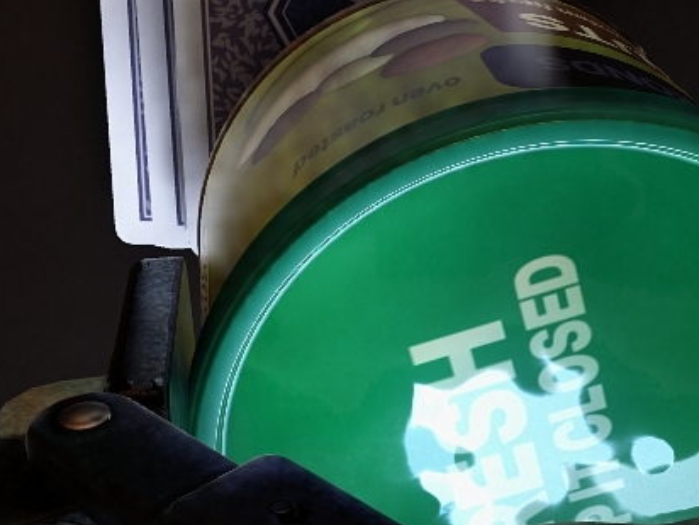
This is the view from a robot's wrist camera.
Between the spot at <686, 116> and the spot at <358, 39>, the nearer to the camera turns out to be the spot at <686, 116>.
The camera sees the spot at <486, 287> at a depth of fourteen centimetres.
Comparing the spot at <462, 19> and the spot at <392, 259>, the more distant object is the spot at <462, 19>.
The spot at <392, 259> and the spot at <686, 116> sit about three centimetres from each other.
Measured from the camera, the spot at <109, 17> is twenty-one centimetres away.
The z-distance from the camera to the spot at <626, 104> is thirteen centimetres.
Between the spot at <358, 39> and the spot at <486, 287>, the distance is five centimetres.
